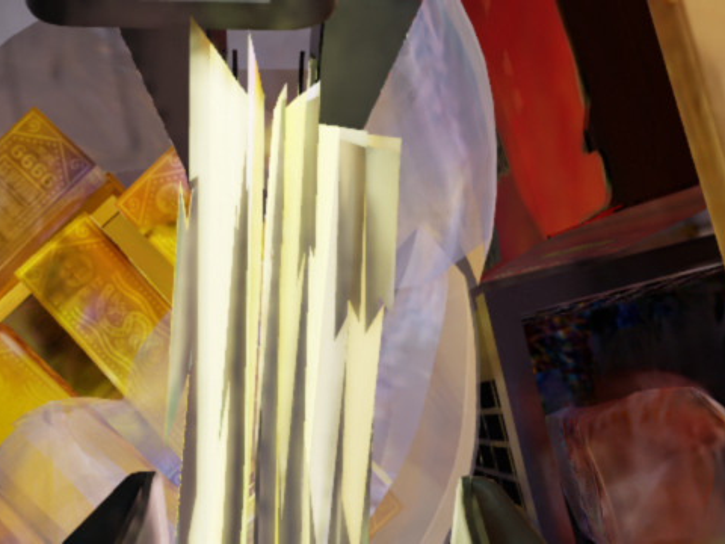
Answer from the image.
Question: Gripper needs to go left or right to reach the spot at pixel column 204, row 401?
Answer: Going by the photo, left.

Question: In the photo, does the spot at pixel column 195, row 215 appear to the left of the hand? (yes/no)
Answer: Yes.

Question: how far from the spot at pixel column 185, row 374 are the gripper tips right now
Answer: It measures 0.021 meters.

Question: Find the depth of the spot at pixel column 195, row 215.
Answer: About 0.097 meters from the camera.

Question: Along the gripper's forward direction, how far do the fingertips have left to the spot at pixel column 204, row 401?
Answer: Around 0.008 meters to go.

